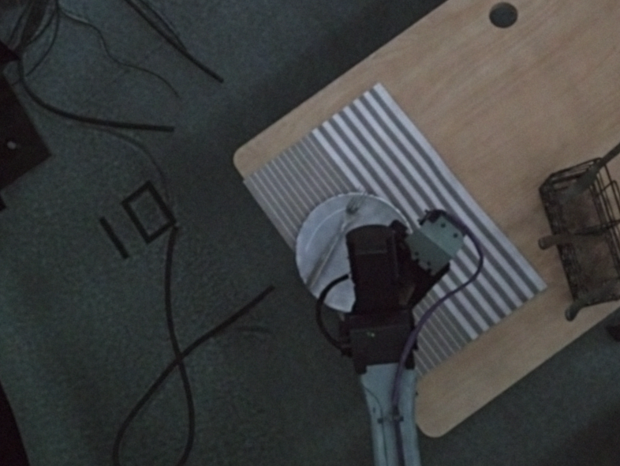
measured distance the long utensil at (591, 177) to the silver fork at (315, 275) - 46 centimeters
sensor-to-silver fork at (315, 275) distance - 119 centimeters
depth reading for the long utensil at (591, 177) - 108 centimeters
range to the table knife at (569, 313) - 95 centimeters
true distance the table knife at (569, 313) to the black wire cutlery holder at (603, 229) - 22 centimeters
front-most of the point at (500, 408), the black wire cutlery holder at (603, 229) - The black wire cutlery holder at (603, 229)
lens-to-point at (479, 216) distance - 120 centimeters
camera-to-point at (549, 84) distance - 123 centimeters
